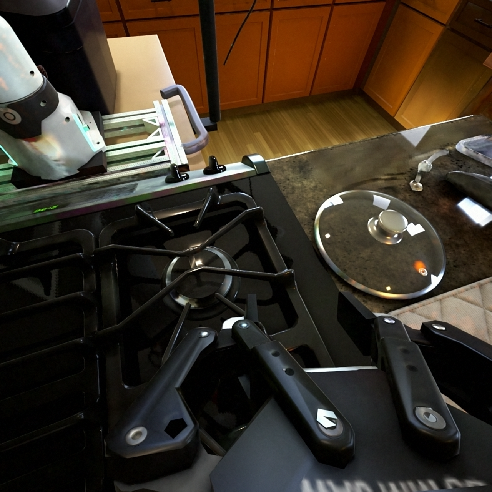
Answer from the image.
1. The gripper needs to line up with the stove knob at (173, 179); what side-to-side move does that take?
Left: 0.163 meters.
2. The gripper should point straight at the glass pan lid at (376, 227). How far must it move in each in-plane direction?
Right: 0.153 meters, then up: 0.028 meters.
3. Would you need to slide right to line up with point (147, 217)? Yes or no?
No.
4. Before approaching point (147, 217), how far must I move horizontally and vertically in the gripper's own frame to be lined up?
Left: 0.162 meters, then up: 0.045 meters.
